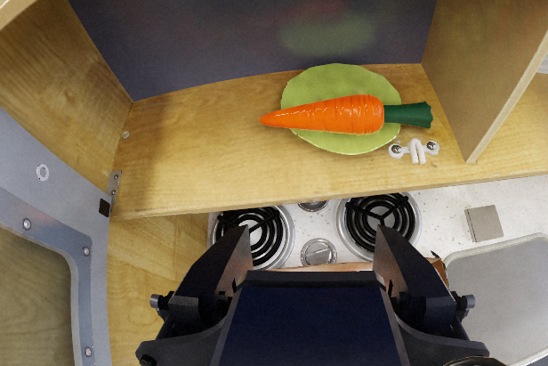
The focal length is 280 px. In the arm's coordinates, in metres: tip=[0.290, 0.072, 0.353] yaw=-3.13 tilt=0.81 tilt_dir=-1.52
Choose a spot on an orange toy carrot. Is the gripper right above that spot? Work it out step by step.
Orange toy carrot: pixel (364, 120)
Going straight down, the gripper lands at: (323, 297)
Offset right in the picture ≈ 0.034 m
Offset up in the picture ≈ 0.093 m
Picture right, in the arm's axes = (cos(yaw), sin(yaw)) = (cos(-3.13), sin(-3.13)) = (-1.000, -0.012)
Picture up, in the arm's axes = (-sin(yaw), cos(yaw)) = (0.012, -1.000)
Move = offset right × picture right + offset up × picture up = 0.034 × (-1.000, -0.012) + 0.093 × (0.012, -1.000) = (-0.033, -0.093) m
Target = tip + move = (0.290, 0.072) + (-0.033, -0.093) = (0.257, -0.021) m
Length of the move = √((-0.033)² + (-0.093)²) = 0.099 m
Lined up (within 0.02 m)? 0.099 ≥ 0.02, so no
